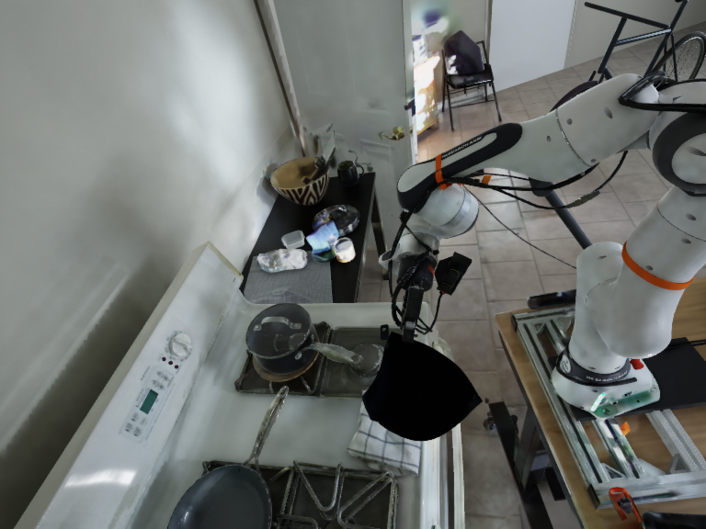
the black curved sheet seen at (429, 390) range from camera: 72 centimeters
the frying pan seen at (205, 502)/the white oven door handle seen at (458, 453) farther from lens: the white oven door handle
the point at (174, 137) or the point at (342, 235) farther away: the point at (342, 235)
